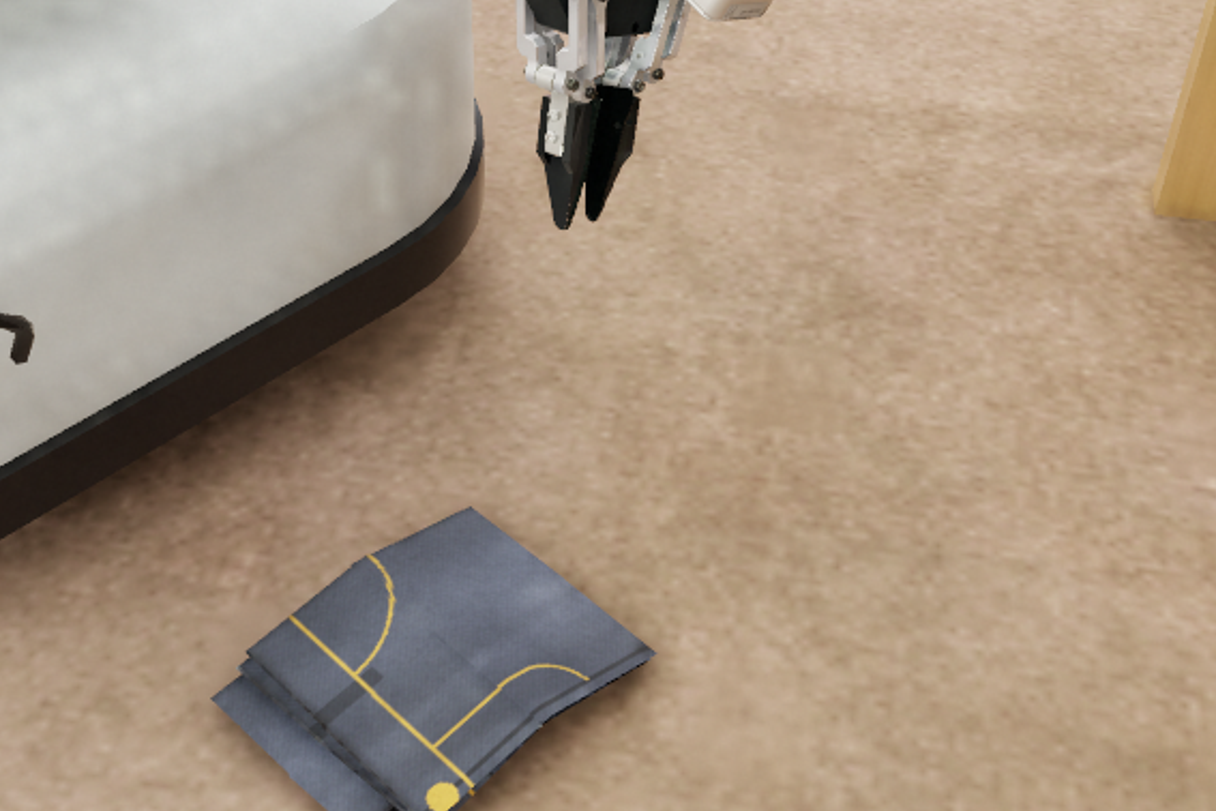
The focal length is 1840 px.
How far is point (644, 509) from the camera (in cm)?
107.3
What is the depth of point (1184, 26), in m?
1.427
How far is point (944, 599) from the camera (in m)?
1.023
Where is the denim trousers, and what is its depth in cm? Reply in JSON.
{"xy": [475, 608], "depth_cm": 98.0}
